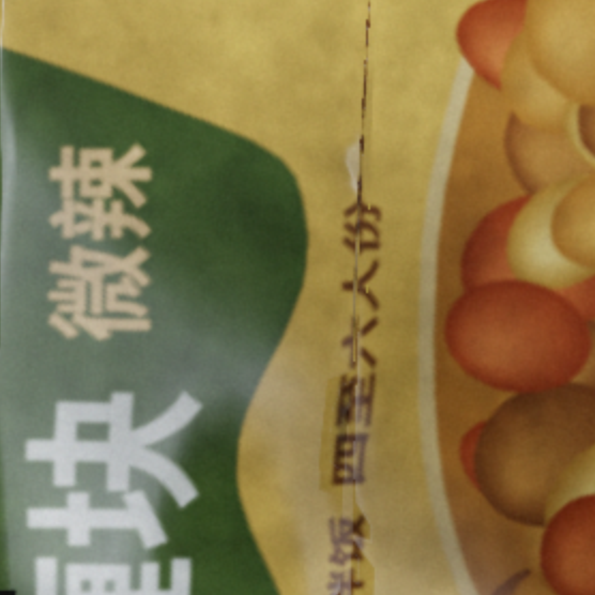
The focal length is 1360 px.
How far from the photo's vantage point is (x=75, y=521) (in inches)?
5.20

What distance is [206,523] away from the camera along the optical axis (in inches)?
5.20

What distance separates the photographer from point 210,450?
132 mm

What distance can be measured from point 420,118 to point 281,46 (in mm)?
15

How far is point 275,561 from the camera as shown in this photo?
132 mm

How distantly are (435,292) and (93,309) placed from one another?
0.033 m

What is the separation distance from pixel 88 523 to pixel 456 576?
0.121 ft

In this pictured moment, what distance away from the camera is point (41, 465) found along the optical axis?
131 mm

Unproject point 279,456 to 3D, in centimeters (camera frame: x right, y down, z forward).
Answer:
(-0.2, 1.6, 13.2)

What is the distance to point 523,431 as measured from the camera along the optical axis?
0.134m

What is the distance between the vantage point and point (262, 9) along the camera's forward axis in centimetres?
13.2

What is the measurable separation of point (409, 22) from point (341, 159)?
15 millimetres

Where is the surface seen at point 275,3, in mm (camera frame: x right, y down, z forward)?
(-2, -28, 133)

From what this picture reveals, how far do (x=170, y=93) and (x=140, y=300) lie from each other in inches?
0.78

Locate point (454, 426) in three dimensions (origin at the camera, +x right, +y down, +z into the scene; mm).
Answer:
(16, 13, 133)

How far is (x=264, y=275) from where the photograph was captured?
0.132m

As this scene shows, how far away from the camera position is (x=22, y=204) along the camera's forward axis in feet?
0.429
